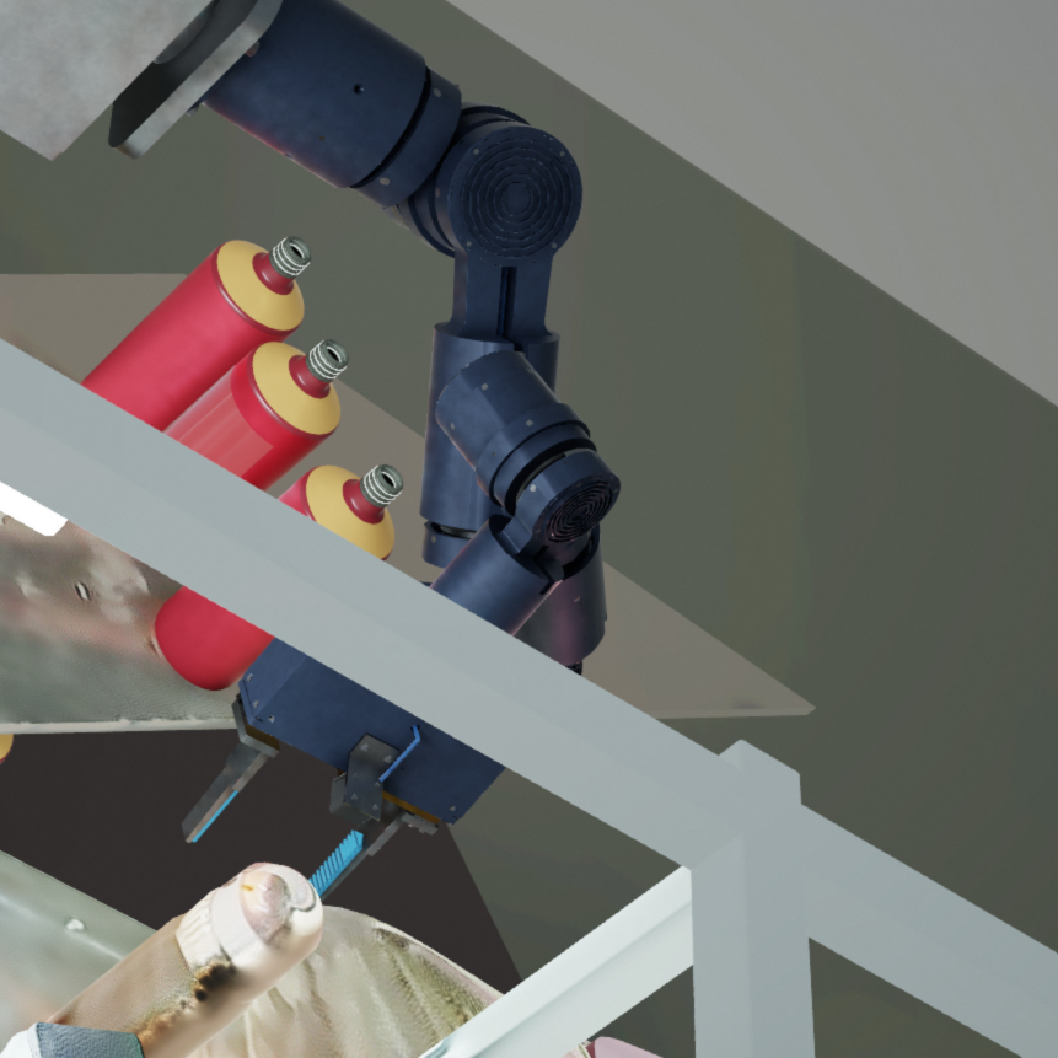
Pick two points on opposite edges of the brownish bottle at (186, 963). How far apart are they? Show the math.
Real size ≈ 7.2 cm
Edges: (159, 929), (233, 1021)
Size in pixels = √((233 − 159)² + (1021 − 929)²) = 118 px
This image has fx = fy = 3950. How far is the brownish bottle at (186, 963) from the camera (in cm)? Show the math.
Depth = focal length × real size / size in pixels = 3950 × 7.2 / 118 = 241.0 cm
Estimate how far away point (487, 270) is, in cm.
251.9
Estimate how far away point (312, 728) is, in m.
2.363
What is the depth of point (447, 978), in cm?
254.3
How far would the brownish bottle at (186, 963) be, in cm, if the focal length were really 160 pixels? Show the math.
Depth = focal length × real size / size in pixels = 160 × 7.2 / 118 = 9.8 cm
